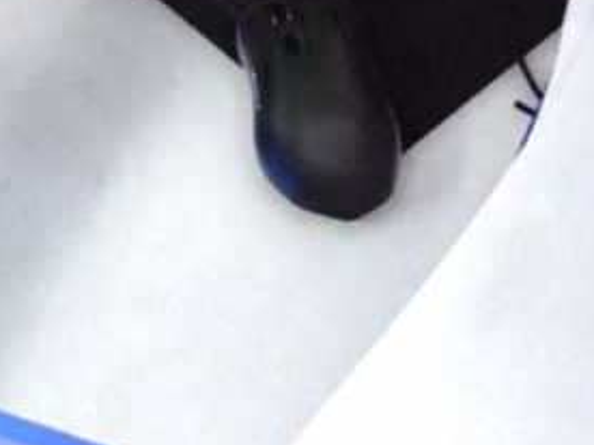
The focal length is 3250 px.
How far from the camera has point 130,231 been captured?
150.3 centimetres

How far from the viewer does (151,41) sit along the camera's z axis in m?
1.565

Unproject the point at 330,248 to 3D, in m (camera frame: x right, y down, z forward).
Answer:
(0.015, 0.012, 1.492)

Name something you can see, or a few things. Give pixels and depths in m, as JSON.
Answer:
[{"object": "mouse", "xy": [330, 65], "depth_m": 1.495}]

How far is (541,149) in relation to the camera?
1.374 metres

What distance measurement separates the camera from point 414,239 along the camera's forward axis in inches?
58.77

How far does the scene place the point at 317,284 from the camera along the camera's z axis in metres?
1.482

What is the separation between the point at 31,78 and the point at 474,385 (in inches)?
13.53

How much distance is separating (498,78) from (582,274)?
0.227 metres

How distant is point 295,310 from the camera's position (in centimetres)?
147.4

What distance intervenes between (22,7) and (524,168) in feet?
1.057

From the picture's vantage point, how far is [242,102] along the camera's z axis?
1542 millimetres

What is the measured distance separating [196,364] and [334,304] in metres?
0.069

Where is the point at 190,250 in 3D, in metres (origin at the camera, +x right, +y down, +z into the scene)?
(-0.049, 0.013, 1.496)

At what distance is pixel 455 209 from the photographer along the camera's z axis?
1.501 m
